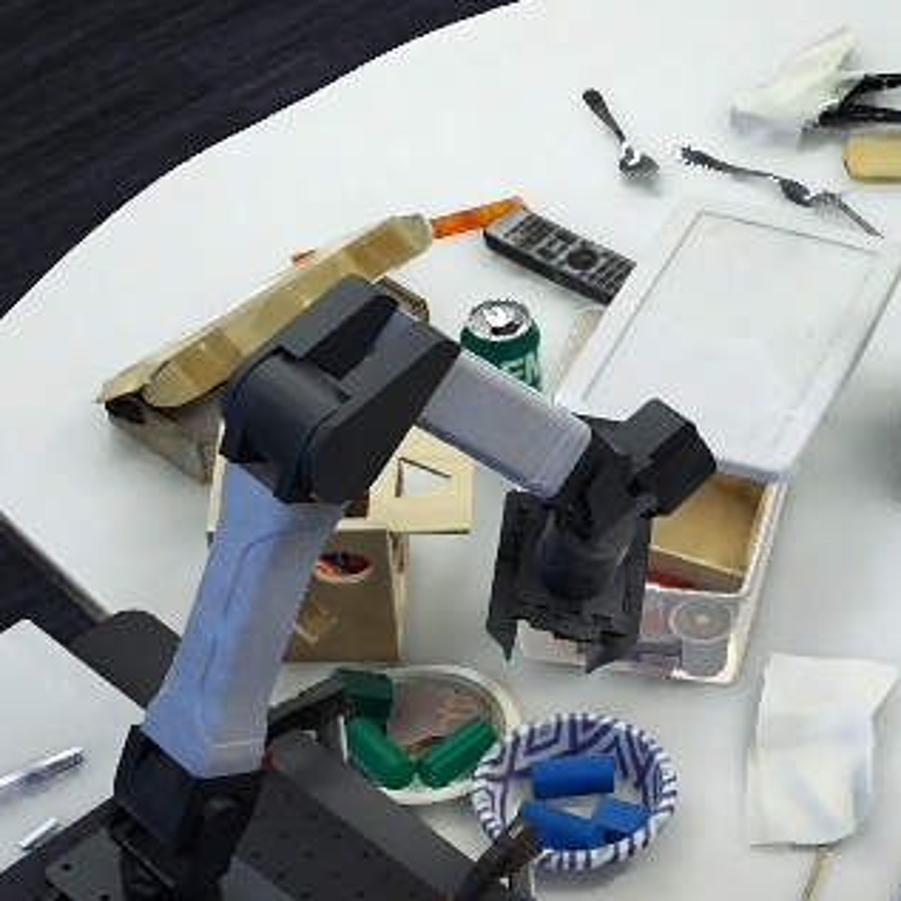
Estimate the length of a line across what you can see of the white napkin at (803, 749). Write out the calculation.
Physical size ≈ 9.4 cm
Endpoints: (753, 740), (871, 763)
Apparent size = sqrt((871 - 753)^2 + (763 - 740)^2) = 120 px
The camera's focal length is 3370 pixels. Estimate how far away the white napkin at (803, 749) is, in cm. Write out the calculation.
Distance = focal length * physical size / apparent size = 3370 * 9.4 / 120 = 264.0 cm
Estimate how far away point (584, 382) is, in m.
2.656
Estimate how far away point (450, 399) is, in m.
2.069
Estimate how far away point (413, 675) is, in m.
2.595
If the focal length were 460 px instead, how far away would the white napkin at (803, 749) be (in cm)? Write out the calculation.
Distance = focal length * physical size / apparent size = 460 * 9.4 / 120 = 36.0 cm
